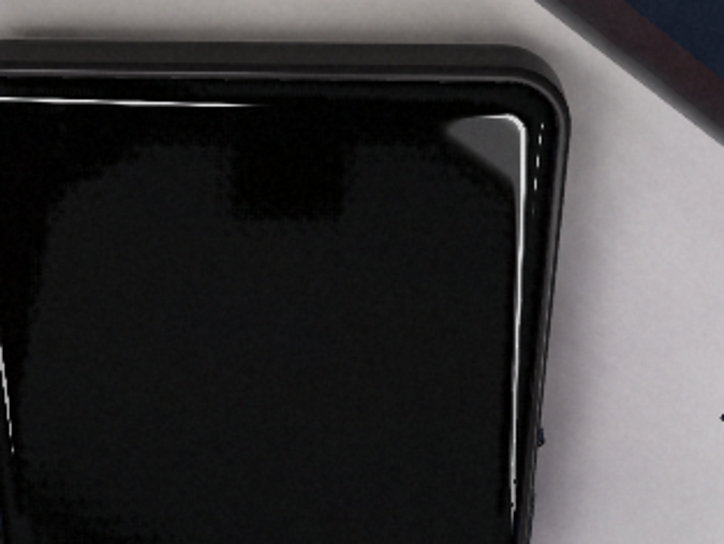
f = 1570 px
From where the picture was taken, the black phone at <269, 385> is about 0.193 m away.
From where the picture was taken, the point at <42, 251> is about 0.183 m away.
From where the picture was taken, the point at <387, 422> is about 0.196 m away.
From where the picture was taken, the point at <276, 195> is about 0.180 m away.
